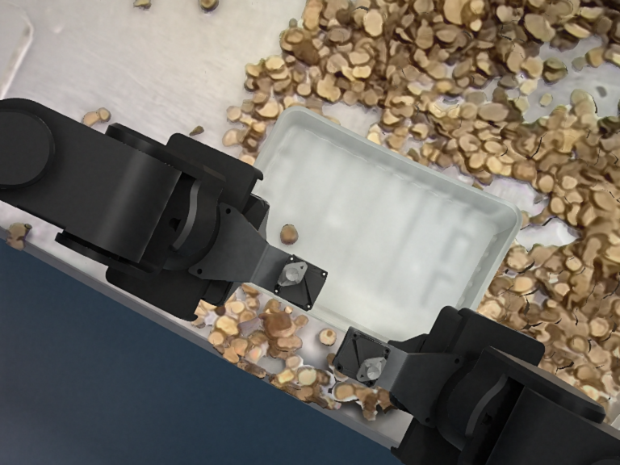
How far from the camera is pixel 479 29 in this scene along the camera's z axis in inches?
50.78

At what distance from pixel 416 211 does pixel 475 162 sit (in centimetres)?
12.1

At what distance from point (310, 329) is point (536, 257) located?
17.7 centimetres

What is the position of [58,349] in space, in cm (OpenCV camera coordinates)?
(-29.9, 13.9, 197.2)

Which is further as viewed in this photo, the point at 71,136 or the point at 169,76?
the point at 169,76

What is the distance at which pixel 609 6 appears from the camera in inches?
51.21

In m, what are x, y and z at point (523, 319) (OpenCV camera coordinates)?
(0.155, 0.063, 1.204)

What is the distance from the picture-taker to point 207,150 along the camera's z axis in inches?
39.85

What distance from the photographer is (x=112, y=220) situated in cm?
90.9

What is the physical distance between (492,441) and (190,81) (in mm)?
432

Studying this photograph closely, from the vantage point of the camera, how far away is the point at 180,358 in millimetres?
1976

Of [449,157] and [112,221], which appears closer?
[112,221]

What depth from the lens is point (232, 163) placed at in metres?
1.004

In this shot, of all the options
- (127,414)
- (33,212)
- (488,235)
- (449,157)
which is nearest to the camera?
(33,212)

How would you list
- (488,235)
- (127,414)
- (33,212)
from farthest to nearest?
(127,414) > (488,235) > (33,212)

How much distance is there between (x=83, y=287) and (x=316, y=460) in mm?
350

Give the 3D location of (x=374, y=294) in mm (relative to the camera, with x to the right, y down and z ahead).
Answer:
(44, 42, 1125)

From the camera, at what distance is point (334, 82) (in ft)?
4.162

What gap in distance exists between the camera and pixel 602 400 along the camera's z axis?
3.904ft

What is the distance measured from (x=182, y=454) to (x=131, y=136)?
1064 millimetres

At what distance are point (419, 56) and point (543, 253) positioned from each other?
0.597 feet

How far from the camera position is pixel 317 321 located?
47.61 inches

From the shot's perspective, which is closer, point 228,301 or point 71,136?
point 71,136
